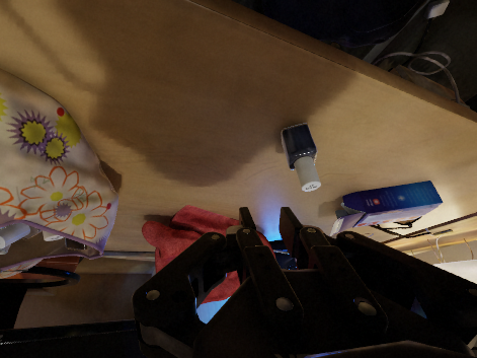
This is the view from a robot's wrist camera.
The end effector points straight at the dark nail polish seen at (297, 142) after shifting 3.7 centimetres right and 5.3 centimetres up.
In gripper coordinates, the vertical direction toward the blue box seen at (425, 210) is down.
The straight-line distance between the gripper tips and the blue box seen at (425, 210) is 32.1 centimetres.
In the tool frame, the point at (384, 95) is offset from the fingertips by 11.0 centimetres right, 9.4 centimetres up and 5.6 centimetres forward.
